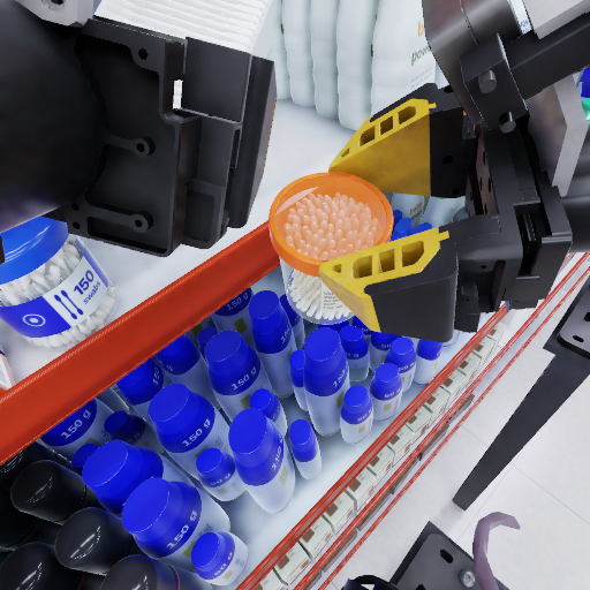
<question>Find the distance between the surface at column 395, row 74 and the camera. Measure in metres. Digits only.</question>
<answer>0.341</answer>
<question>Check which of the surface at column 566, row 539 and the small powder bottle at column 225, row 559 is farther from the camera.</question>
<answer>surface at column 566, row 539</answer>
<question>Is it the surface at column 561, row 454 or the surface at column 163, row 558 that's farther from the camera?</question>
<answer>surface at column 561, row 454</answer>
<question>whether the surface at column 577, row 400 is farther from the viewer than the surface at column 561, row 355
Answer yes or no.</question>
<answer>Yes</answer>
